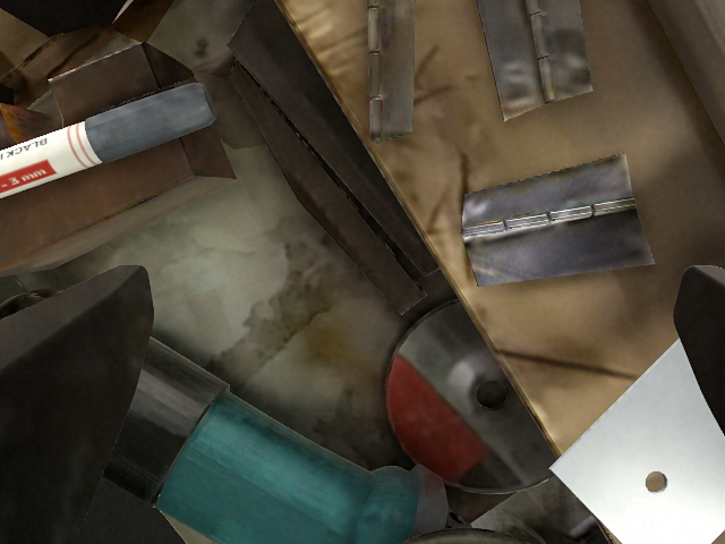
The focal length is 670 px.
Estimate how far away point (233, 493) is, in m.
0.274
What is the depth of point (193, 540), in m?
0.343
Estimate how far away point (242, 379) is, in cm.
33.8
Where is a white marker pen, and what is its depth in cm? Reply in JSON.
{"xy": [23, 171], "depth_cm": 25.0}
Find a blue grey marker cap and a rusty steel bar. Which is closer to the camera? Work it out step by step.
Blue grey marker cap: at (171, 102), depth ≈ 24.4 cm
Rusty steel bar: at (355, 230), depth ≈ 31.3 cm
Depths: 24.4 < 31.3
Closer: blue grey marker cap
